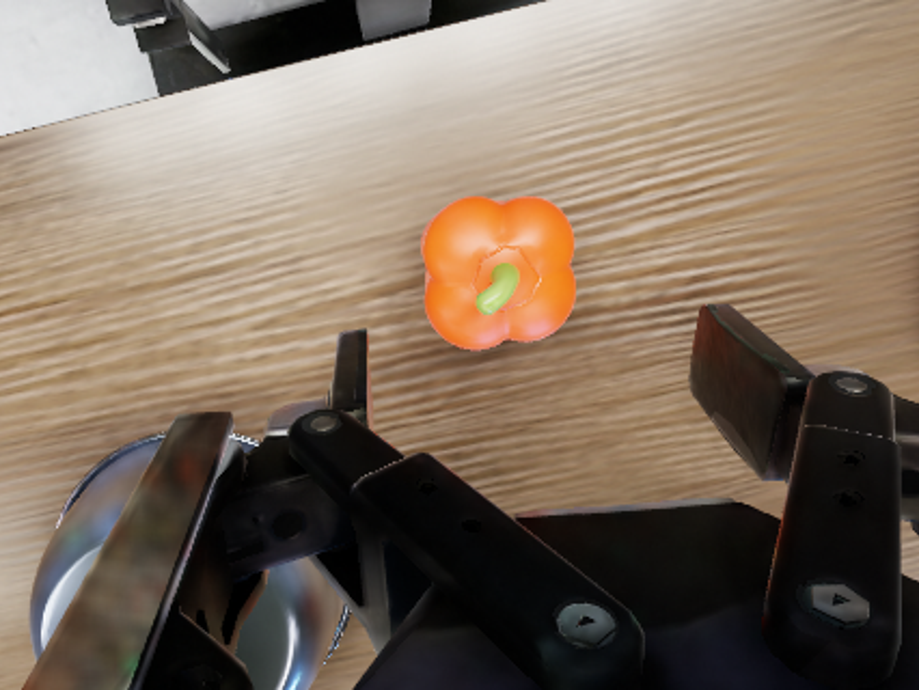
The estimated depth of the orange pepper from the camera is twenty-one centimetres.
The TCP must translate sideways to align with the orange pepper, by one centimetre to the left.
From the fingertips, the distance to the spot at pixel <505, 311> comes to four centimetres.
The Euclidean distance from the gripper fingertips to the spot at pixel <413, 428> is eleven centimetres.
